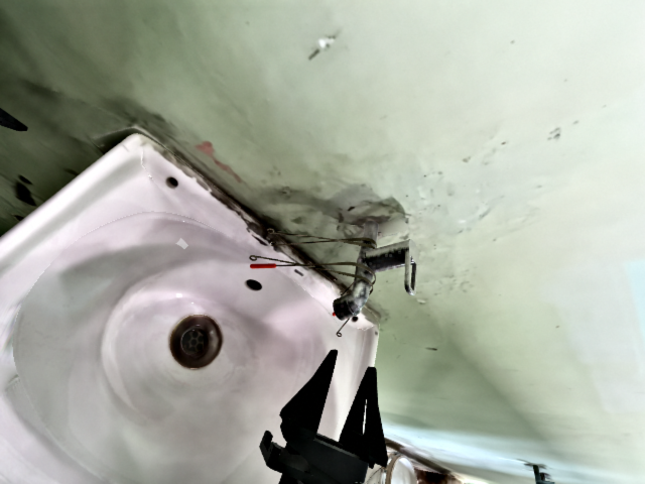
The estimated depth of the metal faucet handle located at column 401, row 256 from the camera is 27 centimeters.
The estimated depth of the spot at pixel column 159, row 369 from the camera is 38 centimeters.
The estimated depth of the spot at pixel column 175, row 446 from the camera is 31 centimeters.
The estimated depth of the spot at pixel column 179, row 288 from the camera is 41 centimeters.
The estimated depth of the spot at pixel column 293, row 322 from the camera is 45 centimeters.
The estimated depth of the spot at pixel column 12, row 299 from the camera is 22 centimeters.
